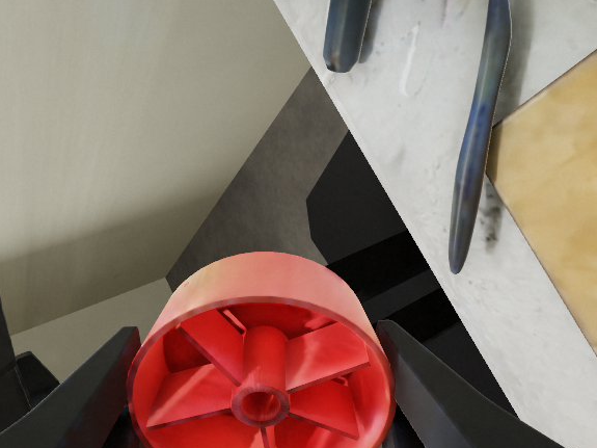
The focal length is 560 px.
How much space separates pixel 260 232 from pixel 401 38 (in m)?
1.558

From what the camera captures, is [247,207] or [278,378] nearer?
[278,378]

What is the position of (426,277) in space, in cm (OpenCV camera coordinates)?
(21.4, 8.9, 95.1)

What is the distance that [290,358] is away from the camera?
0.104m

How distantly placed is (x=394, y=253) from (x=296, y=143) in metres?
0.803

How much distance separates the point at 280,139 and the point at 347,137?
601 millimetres

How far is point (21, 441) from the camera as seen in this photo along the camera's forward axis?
0.214 feet

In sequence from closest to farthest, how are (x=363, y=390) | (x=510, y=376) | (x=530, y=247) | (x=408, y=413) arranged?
(x=408, y=413), (x=363, y=390), (x=530, y=247), (x=510, y=376)

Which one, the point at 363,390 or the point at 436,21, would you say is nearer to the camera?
the point at 363,390

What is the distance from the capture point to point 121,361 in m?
0.092

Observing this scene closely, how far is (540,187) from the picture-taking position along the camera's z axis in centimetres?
24.0

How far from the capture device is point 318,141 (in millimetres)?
1451

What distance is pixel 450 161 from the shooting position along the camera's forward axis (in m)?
0.282

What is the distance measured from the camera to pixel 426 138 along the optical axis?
0.949 feet

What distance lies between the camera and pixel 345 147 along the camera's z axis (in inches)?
39.85

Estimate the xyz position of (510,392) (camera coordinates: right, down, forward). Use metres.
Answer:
(0.110, 0.088, 0.296)

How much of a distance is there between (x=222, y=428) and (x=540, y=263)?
18.3 cm

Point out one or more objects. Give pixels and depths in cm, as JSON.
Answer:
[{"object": "blue-grey toothbrush", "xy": [492, 54], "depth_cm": 22.8}, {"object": "red round cap", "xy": [217, 359], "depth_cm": 9.4}, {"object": "dark screwdriver", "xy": [343, 47], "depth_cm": 28.9}]
